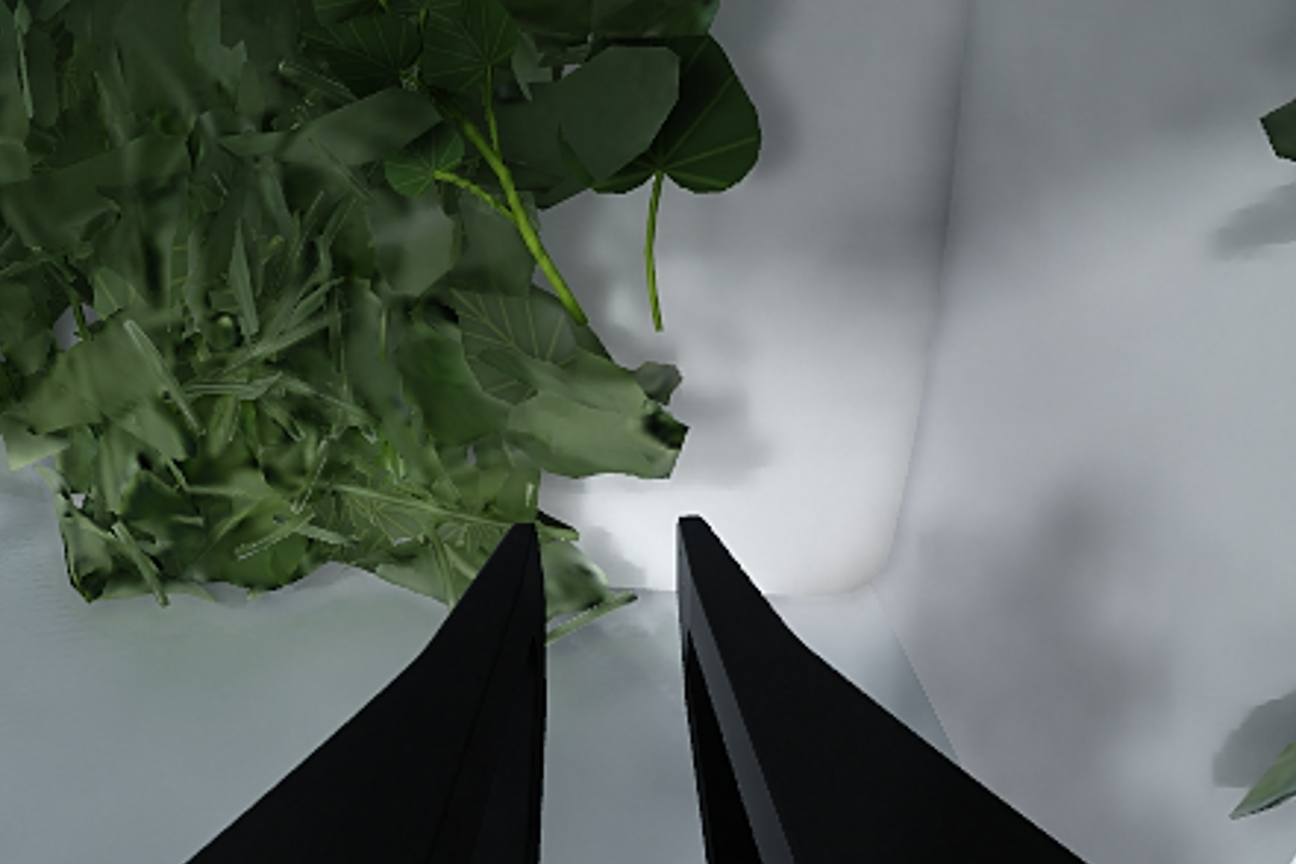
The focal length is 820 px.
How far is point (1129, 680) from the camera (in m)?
0.19
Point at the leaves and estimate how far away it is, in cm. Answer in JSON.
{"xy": [198, 151], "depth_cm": 29.1}
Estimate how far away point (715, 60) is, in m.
0.28
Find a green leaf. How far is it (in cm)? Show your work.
Position in the image: (709, 133)
Edges: (613, 193), (757, 113)
Size in pixels = √((757 - 613)² + (193 - 113)²) = 165 px
Physical size ≈ 6.0 cm
Depth = focal length × physical size / size in pixels = 820 × 6.0 / 165 = 29.8 cm
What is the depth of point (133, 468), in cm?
34.5
